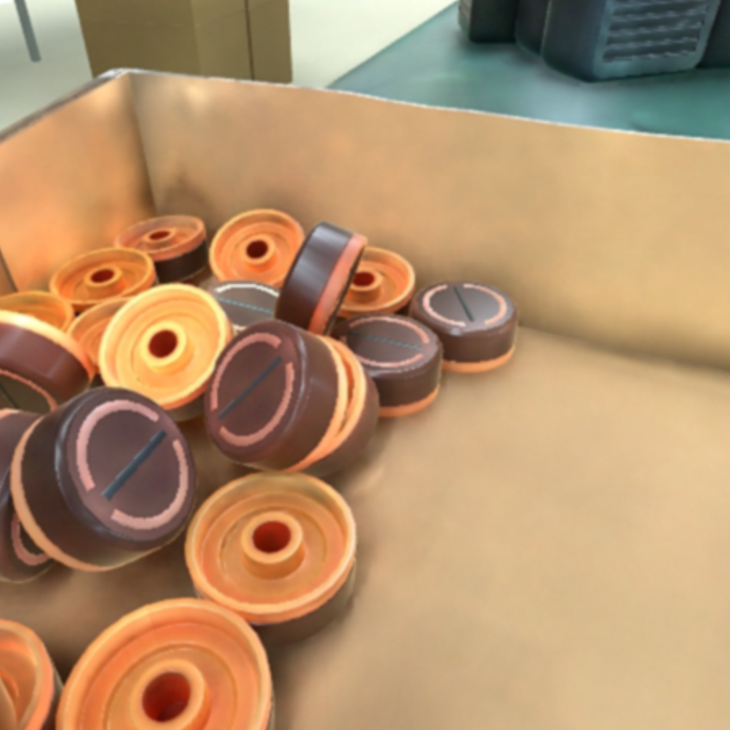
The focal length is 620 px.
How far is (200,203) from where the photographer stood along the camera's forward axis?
0.613 feet

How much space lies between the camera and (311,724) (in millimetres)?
86

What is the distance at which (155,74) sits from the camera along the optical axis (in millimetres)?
169

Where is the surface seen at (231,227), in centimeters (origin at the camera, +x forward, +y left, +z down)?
(17.2, 3.8, -3.9)

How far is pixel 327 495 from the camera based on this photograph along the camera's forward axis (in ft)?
0.34

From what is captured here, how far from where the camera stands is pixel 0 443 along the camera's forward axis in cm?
9.0

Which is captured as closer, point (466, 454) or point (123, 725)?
point (123, 725)

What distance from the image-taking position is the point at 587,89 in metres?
0.37

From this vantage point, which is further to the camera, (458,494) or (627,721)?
(458,494)

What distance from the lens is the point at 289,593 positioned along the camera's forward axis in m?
0.09

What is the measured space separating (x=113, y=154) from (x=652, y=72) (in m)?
0.34

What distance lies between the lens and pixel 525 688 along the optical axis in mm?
91

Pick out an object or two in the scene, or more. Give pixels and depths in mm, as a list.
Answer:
- short orange cylinder [139, 260]: 167 mm

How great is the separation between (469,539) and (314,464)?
30mm

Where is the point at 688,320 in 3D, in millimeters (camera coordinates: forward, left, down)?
(151, -77, -11)

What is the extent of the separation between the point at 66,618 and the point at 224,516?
2.9 cm

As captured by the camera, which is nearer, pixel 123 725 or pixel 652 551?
pixel 123 725

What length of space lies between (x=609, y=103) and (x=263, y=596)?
0.35 meters
